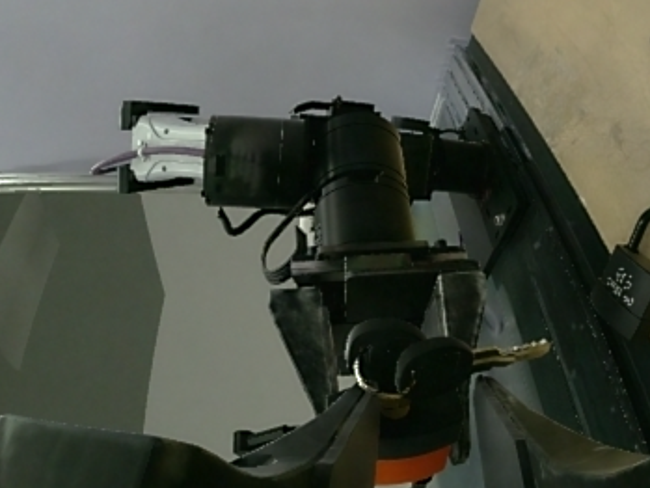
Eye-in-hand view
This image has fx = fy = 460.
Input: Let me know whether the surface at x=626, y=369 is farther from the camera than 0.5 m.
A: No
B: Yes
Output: A
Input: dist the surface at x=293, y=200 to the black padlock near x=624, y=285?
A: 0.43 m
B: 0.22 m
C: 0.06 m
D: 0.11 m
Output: B
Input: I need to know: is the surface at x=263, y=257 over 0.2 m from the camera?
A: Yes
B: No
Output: A
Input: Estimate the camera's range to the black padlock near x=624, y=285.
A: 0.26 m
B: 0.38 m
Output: A
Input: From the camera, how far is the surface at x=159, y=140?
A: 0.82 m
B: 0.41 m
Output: B
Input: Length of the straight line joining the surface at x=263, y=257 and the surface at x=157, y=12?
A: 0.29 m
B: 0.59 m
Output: B
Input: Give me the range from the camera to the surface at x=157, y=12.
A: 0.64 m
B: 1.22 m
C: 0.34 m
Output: A
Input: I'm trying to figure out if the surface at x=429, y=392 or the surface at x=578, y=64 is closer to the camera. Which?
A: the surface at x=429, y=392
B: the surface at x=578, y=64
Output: A
